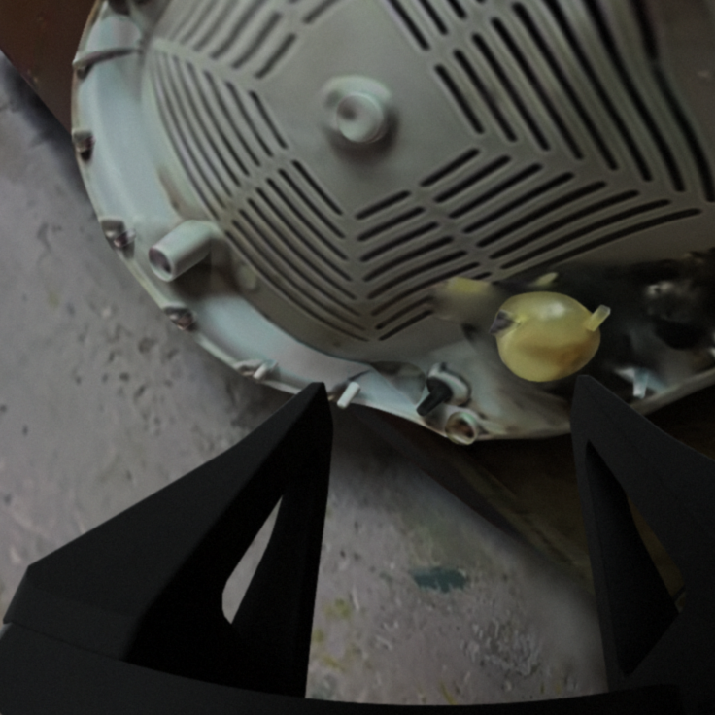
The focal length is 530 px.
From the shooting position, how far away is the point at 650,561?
0.087 meters

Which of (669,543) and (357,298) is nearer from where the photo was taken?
(669,543)

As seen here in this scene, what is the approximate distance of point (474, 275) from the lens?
186mm

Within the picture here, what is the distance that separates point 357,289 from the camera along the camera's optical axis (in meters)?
0.205

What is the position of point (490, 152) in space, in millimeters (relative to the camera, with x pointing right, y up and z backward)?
(37, 58, -140)

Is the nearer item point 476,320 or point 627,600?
point 627,600

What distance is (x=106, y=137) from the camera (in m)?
0.201

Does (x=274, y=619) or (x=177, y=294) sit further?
(x=177, y=294)

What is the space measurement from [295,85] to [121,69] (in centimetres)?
11.0

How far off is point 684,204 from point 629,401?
100 mm

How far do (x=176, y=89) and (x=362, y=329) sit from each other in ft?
0.418

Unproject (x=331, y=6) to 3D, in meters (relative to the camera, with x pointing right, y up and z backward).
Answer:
(-0.011, 0.099, -0.129)

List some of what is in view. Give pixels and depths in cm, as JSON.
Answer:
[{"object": "cream rounded knob", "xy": [549, 338], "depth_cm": 17.9}]

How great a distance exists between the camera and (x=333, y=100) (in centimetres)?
14.4

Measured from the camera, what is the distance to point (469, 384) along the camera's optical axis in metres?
0.247

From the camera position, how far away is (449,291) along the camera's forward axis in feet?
0.653

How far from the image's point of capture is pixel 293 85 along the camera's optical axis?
148 mm

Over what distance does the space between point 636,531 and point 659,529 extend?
0.031 meters
